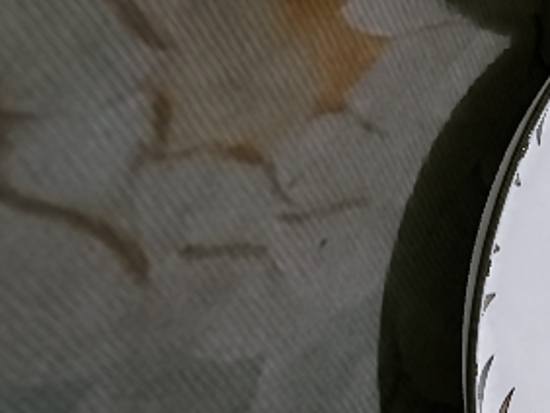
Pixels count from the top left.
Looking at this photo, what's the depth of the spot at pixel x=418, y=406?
19.3 centimeters
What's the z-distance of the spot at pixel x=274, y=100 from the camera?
15.2 centimeters
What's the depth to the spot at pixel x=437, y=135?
17.8 centimeters
